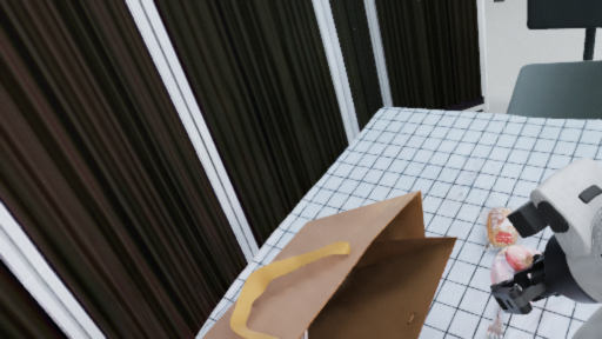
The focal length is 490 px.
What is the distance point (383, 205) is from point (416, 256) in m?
0.097

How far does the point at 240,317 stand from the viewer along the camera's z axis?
66.3 centimetres

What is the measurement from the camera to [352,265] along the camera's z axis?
57.2 centimetres

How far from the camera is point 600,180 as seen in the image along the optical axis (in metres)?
0.427

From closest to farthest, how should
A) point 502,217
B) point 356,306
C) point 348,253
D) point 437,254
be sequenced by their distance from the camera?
point 348,253, point 437,254, point 356,306, point 502,217

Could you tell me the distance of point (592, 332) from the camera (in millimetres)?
93

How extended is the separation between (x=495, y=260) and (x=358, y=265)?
12.63 inches

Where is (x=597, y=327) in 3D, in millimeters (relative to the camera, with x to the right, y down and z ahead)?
(55, 30, 92)

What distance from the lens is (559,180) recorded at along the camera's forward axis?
1.412ft

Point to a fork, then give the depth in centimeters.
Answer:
(497, 324), 74.4 centimeters

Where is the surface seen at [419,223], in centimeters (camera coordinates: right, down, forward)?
(15.6, 7.0, 64.9)

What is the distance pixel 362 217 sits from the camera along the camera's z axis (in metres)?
0.709

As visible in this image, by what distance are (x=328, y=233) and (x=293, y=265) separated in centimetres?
10.7

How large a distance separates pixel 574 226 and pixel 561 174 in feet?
0.163

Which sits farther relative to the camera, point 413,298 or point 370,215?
point 370,215

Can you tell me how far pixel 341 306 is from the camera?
790 mm

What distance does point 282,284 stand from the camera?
697mm

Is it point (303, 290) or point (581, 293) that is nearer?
point (581, 293)
